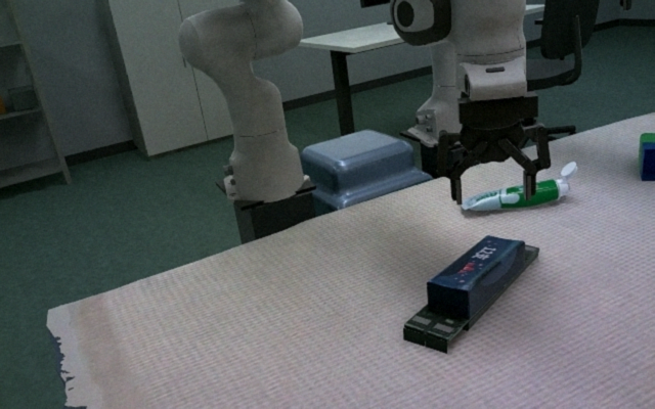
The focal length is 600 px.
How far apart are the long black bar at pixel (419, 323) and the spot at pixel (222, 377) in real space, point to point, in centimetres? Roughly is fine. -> 25 cm
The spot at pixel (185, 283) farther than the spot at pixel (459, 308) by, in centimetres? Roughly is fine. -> 22 cm
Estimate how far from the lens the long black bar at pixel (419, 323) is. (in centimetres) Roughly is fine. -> 74 cm
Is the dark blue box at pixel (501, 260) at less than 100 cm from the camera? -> Yep
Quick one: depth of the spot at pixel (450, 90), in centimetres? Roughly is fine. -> 138 cm
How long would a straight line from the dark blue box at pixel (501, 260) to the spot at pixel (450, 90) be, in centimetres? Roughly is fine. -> 69 cm
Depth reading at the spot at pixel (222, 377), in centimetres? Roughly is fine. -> 73 cm
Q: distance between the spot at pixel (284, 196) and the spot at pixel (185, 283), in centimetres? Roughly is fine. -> 35 cm
